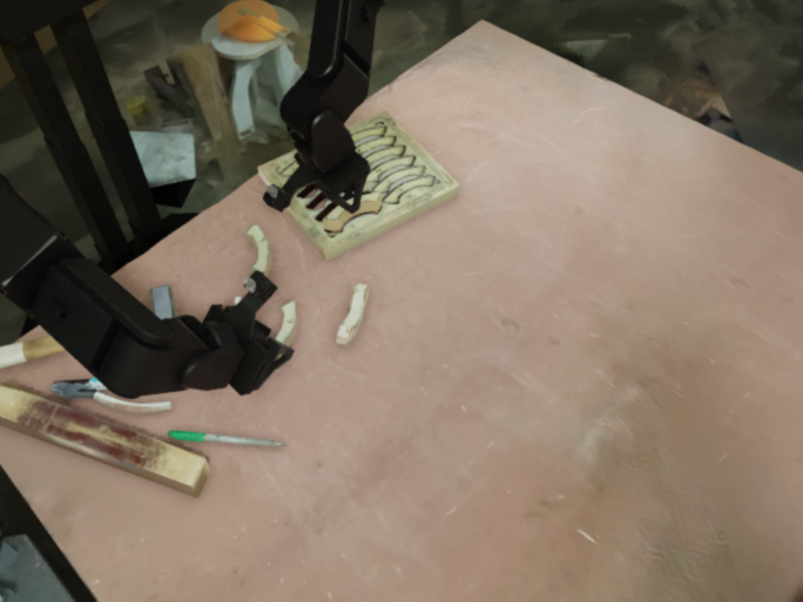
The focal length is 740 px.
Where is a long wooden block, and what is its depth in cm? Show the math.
Pixel: (196, 471)
Edges: (89, 458), (103, 420)
Size in pixels = √((103 - 89)² + (458 - 420)²) = 40 px
True size ≈ 4.9 cm
Depth = focal length × true size / size in pixels = 740 × 4.9 / 40 = 90.7 cm
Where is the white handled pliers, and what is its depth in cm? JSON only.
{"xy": [65, 390], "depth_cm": 93.6}
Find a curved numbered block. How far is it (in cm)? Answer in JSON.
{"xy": [289, 336], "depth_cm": 96.2}
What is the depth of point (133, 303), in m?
0.773
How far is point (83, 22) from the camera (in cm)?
127.3
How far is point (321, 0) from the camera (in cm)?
94.4
